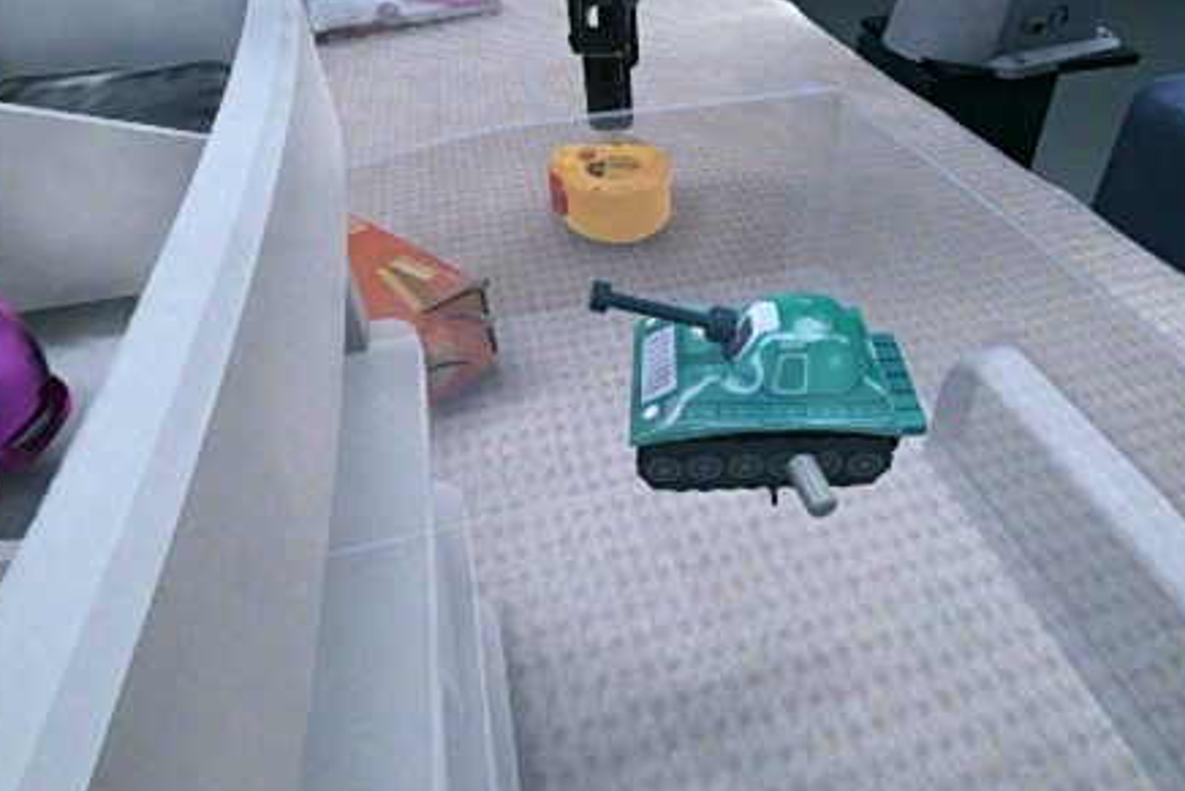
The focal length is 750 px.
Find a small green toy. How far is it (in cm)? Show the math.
Position in the image: (833, 390)
Edge pixels: (631, 394), (923, 412)
Span in pixels = √((923 - 631)² + (412 - 394)²) = 293 px
True span ≈ 5.4 cm
Depth = focal length × true span / span in pixels = 750 × 5.4 / 293 = 13.8 cm
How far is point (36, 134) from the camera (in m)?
0.083
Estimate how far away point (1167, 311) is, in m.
0.403
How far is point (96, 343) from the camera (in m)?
0.089
